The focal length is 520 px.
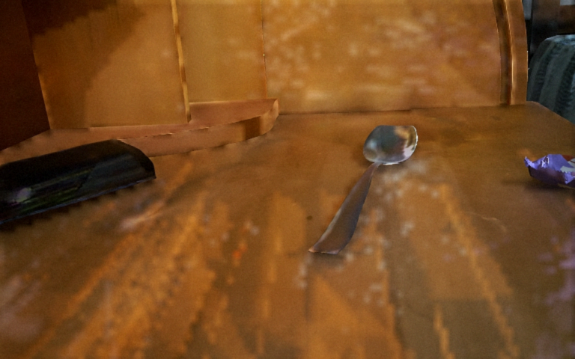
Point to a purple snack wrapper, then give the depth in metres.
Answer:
[552,165], 0.316 metres

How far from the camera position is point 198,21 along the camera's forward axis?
56.4cm

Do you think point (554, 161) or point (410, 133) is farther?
point (410, 133)

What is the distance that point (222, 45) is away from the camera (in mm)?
570

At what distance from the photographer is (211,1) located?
21.87 inches

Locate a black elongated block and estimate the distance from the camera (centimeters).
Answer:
(28,185), 32.2 centimeters

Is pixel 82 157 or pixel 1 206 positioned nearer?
pixel 1 206

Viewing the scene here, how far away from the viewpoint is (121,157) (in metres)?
0.378

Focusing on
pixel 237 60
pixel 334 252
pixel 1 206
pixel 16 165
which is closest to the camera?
pixel 334 252

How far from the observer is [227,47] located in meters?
0.570

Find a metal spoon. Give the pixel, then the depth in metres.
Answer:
(382, 138), 0.420 metres

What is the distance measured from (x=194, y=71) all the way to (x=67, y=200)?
0.934 feet

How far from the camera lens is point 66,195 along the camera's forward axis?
335 millimetres

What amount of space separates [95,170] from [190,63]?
25.8cm

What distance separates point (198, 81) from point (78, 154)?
24.1 centimetres

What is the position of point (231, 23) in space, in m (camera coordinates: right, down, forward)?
(-0.061, -0.169, 0.561)

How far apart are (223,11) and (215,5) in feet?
0.035

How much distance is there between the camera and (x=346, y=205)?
11.79 inches

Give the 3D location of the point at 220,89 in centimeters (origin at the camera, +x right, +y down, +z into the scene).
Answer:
(-7.6, -10.2, 58.6)

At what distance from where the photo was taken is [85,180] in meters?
0.346
